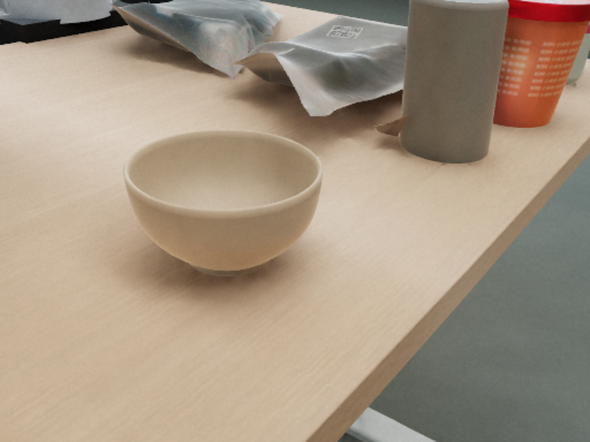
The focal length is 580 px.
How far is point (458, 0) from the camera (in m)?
0.384
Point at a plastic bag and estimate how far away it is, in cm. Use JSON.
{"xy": [371, 53], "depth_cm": 55.7}
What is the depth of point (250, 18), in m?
0.677
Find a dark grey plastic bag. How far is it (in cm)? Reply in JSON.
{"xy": [207, 38], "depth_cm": 61.1}
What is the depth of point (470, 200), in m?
0.394
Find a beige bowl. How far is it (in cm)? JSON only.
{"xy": [227, 174], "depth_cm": 34.4}
